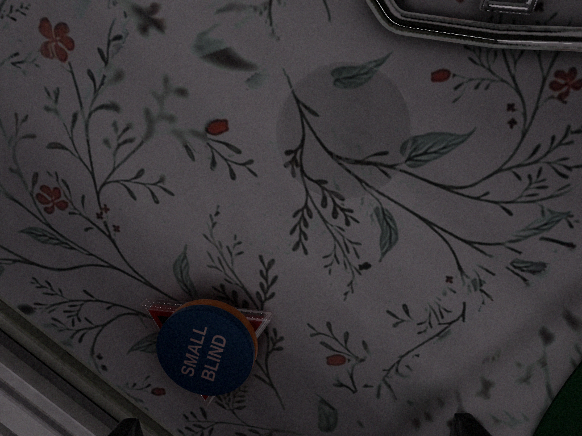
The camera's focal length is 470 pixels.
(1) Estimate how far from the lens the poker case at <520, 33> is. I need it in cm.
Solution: 17.7 cm
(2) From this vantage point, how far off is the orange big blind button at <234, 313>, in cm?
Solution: 22.7 cm
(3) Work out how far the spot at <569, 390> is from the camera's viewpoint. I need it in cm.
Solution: 22.8 cm
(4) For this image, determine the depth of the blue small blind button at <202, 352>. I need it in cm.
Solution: 22.8 cm
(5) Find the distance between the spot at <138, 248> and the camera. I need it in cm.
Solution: 23.8 cm
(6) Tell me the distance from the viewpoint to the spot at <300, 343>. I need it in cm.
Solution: 24.3 cm
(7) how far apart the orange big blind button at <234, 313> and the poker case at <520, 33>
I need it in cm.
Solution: 17.1 cm
